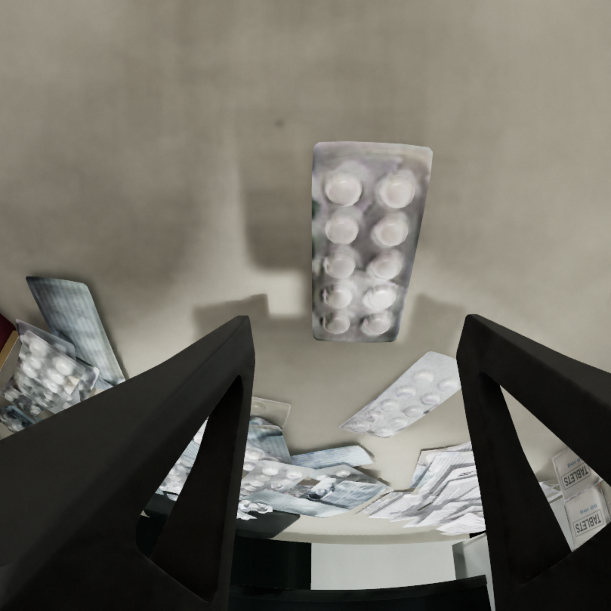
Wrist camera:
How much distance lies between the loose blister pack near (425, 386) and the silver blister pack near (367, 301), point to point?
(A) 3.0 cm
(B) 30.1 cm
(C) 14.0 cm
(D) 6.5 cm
(D)
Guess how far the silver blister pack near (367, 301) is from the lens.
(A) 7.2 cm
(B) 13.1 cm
(B)
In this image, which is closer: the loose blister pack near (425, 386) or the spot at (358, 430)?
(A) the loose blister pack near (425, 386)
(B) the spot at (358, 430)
(A)
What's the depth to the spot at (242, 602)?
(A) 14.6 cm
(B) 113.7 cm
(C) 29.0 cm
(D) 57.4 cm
(C)
